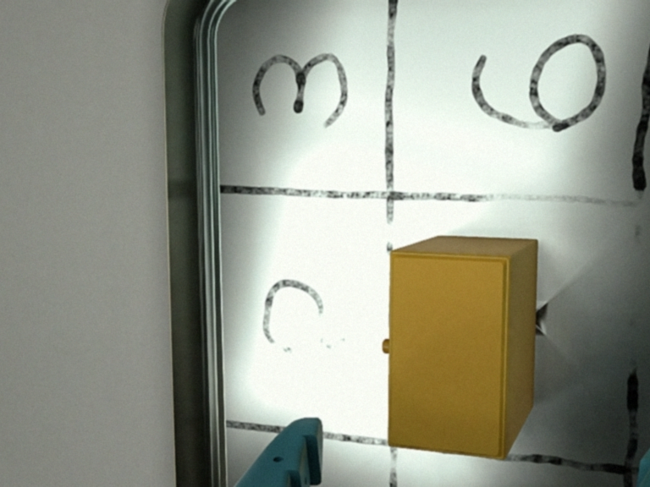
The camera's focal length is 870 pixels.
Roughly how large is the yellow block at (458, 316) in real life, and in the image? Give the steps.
Actual size ≈ 4.8 cm
Edge pixels: (455, 453), (461, 235)
Size in the image = sqrt((461 - 455)^2 + (453 - 235)^2) = 218 px
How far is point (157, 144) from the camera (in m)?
0.231
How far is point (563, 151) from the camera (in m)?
0.197
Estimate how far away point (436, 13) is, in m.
0.203
